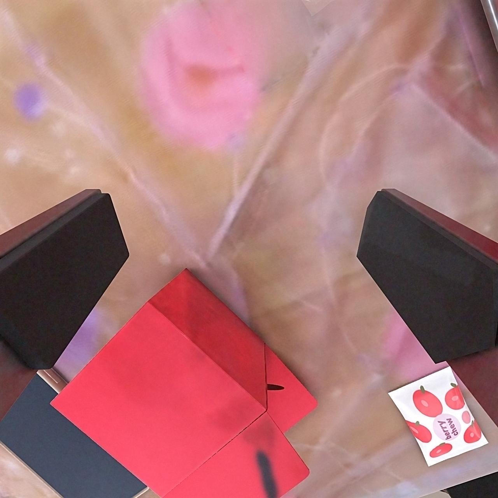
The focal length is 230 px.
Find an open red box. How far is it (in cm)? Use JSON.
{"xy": [153, 372], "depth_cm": 10.5}
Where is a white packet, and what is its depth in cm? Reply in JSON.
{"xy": [426, 419], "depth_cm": 15.4}
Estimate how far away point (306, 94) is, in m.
0.13
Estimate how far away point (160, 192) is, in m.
0.14
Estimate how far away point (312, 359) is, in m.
0.16
